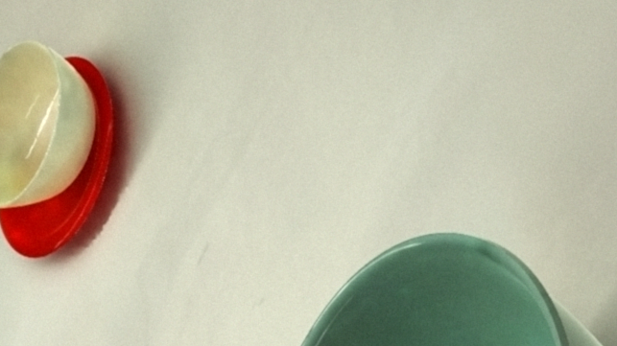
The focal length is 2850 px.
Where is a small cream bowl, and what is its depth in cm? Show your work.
Pixel: (13, 126)
Endpoints: (5, 207), (57, 52)
Apparent span = √((57 - 5)² + (207 - 52)²) = 163 px
True span ≈ 7.7 cm
Distance = focal length × true span / apparent span = 2850 × 7.7 / 163 = 134.6 cm
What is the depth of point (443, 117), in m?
1.166
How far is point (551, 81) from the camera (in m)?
1.117
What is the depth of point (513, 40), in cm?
113.9
